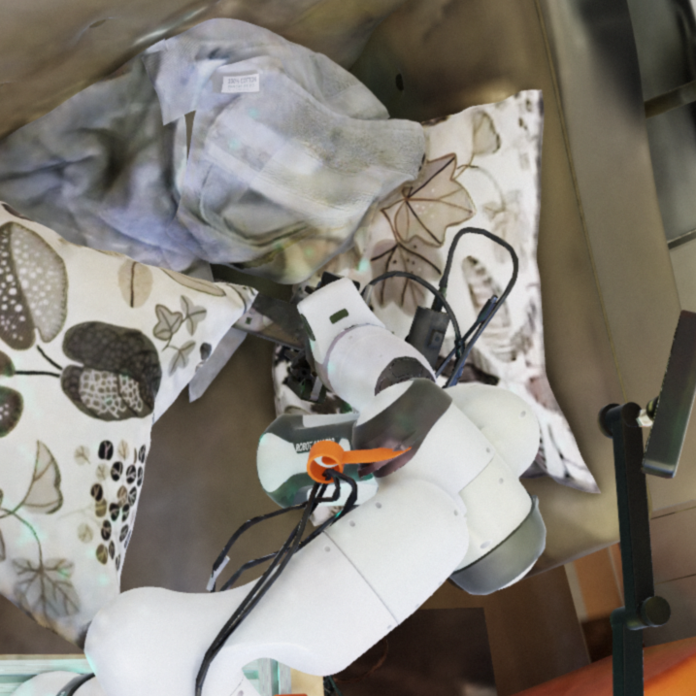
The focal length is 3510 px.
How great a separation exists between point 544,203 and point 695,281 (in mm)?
451

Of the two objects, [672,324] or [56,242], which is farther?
[672,324]

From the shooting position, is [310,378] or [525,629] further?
[525,629]

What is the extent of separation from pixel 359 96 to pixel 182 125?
0.229 m

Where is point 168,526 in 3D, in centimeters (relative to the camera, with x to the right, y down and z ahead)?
(-20.5, 20.4, 400.8)

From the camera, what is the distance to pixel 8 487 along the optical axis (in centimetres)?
370.4

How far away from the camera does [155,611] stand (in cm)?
315.8

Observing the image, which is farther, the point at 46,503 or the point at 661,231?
the point at 661,231

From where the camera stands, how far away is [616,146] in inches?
159.45

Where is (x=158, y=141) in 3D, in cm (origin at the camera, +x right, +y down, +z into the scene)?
(-21.3, -23.2, 395.0)

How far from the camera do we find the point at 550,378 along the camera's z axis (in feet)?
13.039

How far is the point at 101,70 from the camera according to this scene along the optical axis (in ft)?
12.906

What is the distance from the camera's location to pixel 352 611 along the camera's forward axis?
3169 millimetres

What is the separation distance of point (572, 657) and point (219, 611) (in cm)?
162.3

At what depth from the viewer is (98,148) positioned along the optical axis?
3.980m

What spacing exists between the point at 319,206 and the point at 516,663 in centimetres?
96.7

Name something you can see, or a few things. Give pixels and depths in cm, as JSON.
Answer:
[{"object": "crumpled grey cloth", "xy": [302, 123], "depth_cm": 393.8}]

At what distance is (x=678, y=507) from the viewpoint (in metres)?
4.503
